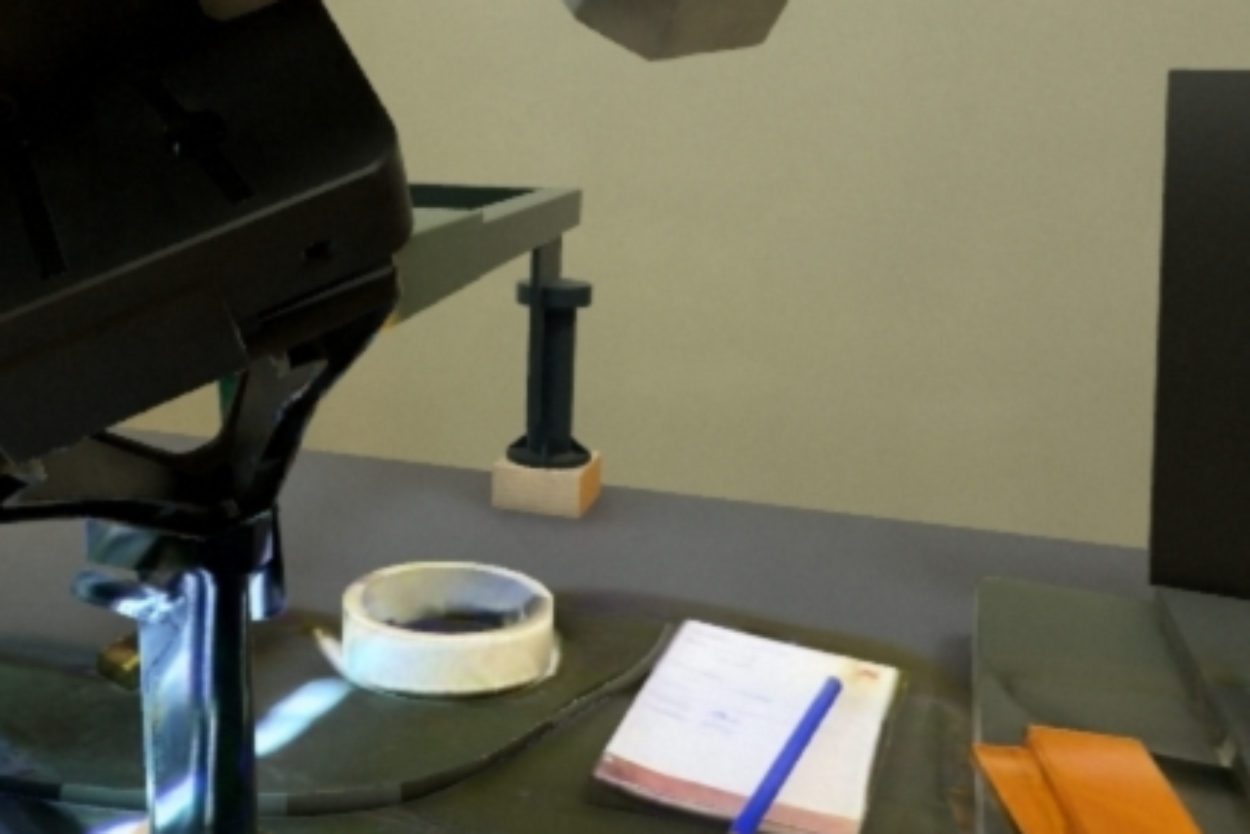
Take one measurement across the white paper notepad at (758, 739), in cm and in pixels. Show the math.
True size ≈ 8.8 cm
Edges: (629, 709), (880, 769)
Size in the image = √((880 − 629)² + (769 − 709)²) = 258 px
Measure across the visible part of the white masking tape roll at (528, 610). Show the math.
True size ≈ 8.5 cm
Edges: (342, 632), (552, 632)
Size in the image = 552 − 342 = 210 px
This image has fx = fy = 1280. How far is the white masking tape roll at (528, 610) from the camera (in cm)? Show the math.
Depth = focal length × true size / size in the image = 1280 × 8.5 / 210 = 51.8 cm
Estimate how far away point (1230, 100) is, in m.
0.567
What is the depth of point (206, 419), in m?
1.435
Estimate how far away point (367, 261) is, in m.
0.120
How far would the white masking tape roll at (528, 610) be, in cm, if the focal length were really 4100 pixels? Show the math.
Depth = focal length × true size / size in the image = 4100 × 8.5 / 210 = 166.0 cm
